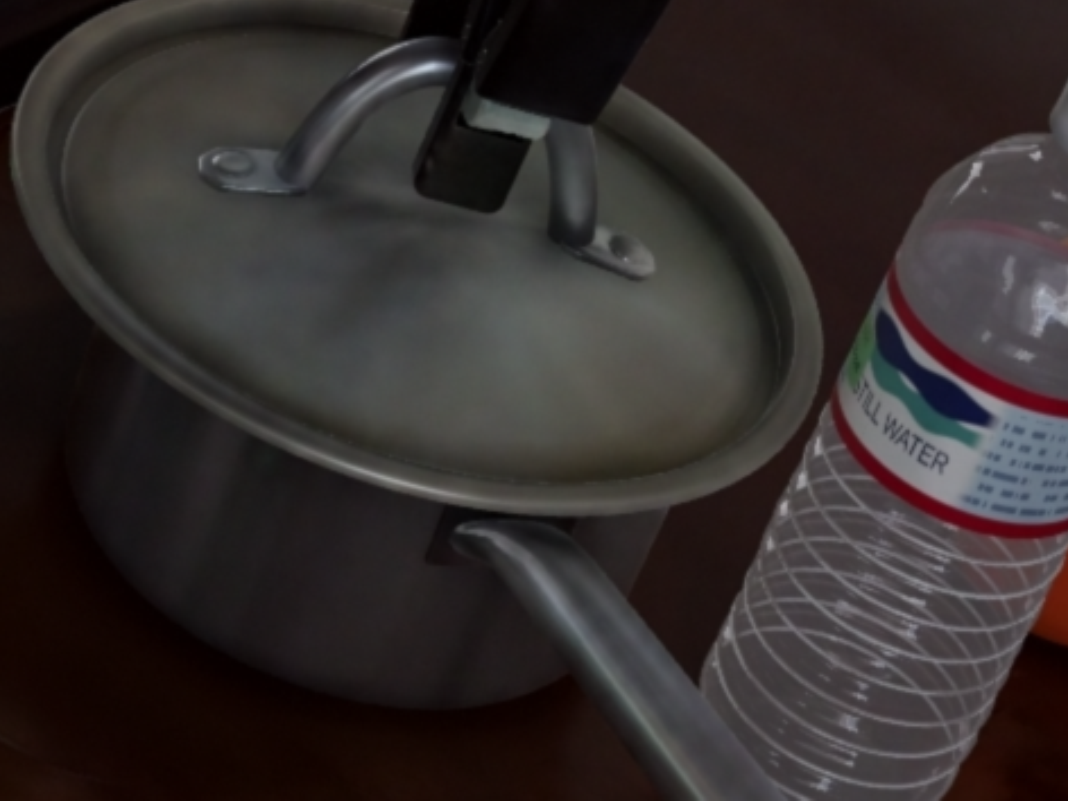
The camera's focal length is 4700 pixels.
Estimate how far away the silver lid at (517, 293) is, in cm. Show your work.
True span ~ 19.2 cm
Endpoints: (23, 92), (807, 412)
Apparent span = sqrt((807 - 23)**2 + (412 - 92)**2) = 847 px
Depth = focal length * true span / apparent span = 4700 * 19.2 / 847 = 106.5 cm
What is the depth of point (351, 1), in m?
1.15
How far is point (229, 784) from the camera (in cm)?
103.2
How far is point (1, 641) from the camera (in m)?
1.05
